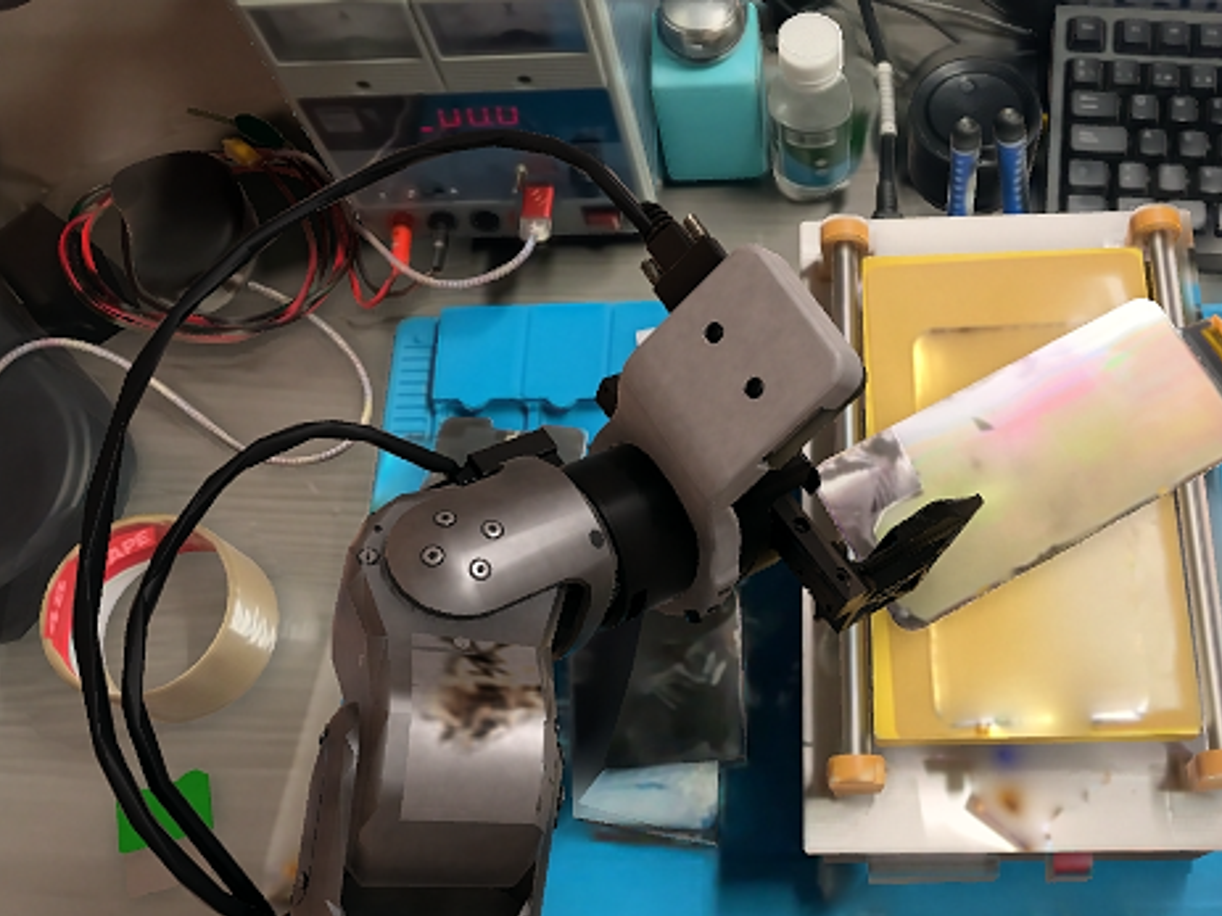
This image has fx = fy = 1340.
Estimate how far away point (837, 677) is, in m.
0.502
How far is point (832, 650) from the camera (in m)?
0.506
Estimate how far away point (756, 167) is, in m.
0.686
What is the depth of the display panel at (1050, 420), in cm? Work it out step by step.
Real span ≈ 7.4 cm
Endpoints: (1017, 359), (1108, 524)
Span in the image = √((1108 − 1017)² + (524 − 359)²) = 188 px
Depth = focal length × real span / span in the image = 1340 × 7.4 / 188 = 52.7 cm
